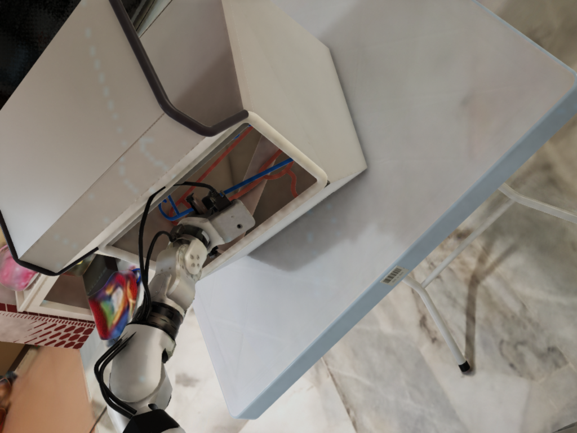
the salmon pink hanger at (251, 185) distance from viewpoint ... 1020mm
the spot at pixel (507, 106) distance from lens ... 808mm
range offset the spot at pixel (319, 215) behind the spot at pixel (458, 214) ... 167mm
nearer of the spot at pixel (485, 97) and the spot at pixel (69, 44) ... the spot at pixel (69, 44)
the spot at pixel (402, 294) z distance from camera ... 1715mm
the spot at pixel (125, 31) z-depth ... 623mm
